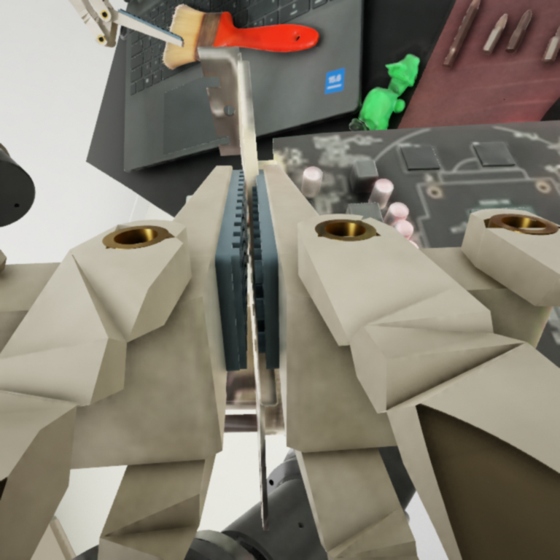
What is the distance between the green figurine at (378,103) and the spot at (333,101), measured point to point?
about 4.7 cm
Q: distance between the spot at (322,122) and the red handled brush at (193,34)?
about 20.0 cm
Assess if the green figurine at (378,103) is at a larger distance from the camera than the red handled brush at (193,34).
no
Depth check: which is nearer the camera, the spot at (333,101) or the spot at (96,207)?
the spot at (333,101)
